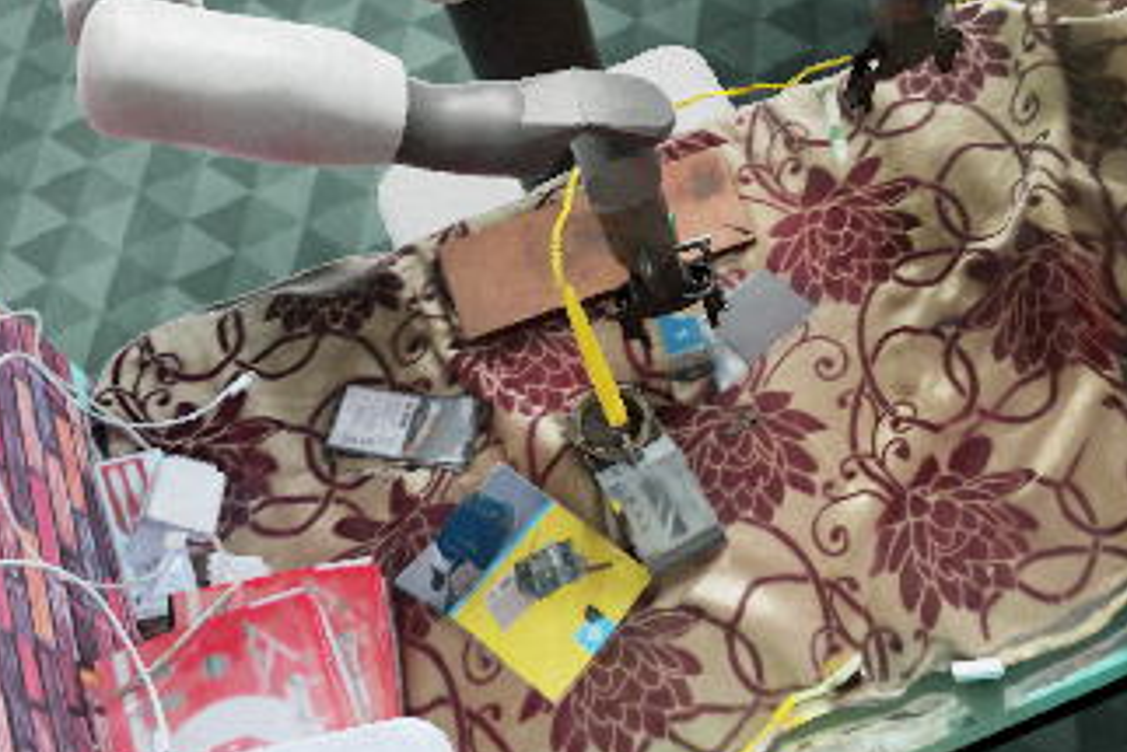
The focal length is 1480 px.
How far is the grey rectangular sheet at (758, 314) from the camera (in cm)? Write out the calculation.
True size ≈ 9.7 cm
Edge pixels: (713, 356), (789, 286)
Size in the image = √((789 - 713)² + (356 - 286)²) = 103 px
Distance from the camera = focal length × true size / size in the image = 1480 × 9.7 / 103 = 139.4 cm
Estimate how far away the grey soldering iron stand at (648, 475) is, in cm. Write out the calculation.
True size ≈ 7.1 cm
Edge pixels: (606, 499), (681, 457)
Size in the image = √((681 - 606)² + (499 - 457)²) = 86 px
Distance from the camera = focal length × true size / size in the image = 1480 × 7.1 / 86 = 122.2 cm
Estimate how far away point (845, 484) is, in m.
1.270
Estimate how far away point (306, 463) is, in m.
1.338
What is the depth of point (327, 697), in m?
1.133
